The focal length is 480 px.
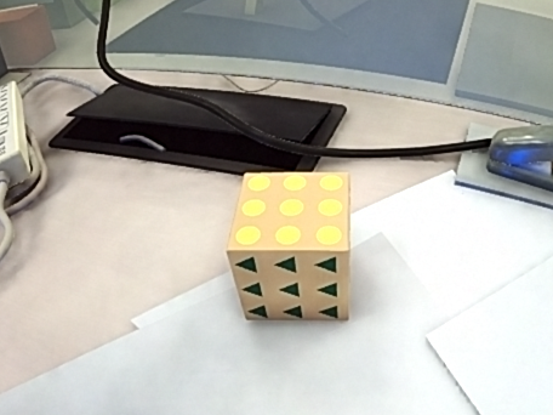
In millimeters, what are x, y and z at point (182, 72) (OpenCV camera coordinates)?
(-106, -147, 507)

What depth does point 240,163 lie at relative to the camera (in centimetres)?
36.1

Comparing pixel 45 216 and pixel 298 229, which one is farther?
pixel 45 216

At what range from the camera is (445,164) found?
13.59 inches

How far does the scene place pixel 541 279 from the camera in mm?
251

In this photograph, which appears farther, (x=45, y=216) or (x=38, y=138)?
(x=38, y=138)

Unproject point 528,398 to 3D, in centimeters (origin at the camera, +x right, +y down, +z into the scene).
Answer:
(12.2, 9.4, 19.8)

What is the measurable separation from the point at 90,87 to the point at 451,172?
0.370 m

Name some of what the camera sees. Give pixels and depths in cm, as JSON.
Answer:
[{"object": "white paper sheet", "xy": [449, 229], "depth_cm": 29.3}, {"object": "tan cube", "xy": [312, 271], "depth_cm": 22.4}]

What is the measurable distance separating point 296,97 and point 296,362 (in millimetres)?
269

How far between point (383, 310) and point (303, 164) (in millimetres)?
137

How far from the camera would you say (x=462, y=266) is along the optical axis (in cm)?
26.9

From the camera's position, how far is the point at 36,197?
14.45 inches

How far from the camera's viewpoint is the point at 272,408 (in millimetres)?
219

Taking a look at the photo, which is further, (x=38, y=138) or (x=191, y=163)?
(x=38, y=138)

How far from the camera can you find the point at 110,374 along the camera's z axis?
0.796 ft

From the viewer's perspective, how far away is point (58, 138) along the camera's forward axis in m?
0.428

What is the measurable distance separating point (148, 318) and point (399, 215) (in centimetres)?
17.1
